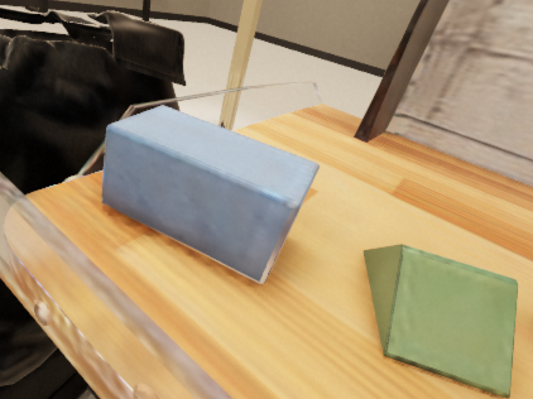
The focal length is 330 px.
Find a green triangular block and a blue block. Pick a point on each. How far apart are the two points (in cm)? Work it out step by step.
Green triangular block: at (427, 327), depth ≈ 8.1 cm
Blue block: at (206, 166), depth ≈ 8.4 cm
Difference in the image plane ≈ 6.8 cm
Depth difference = 8.4 − 8.1 = 0.3 cm
Distance = √(difference in the image plane² + depth difference²) = √(6.8² + 0.3²) = 6.8 cm
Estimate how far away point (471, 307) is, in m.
0.082
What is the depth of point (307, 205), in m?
0.135
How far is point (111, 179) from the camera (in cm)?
10.1
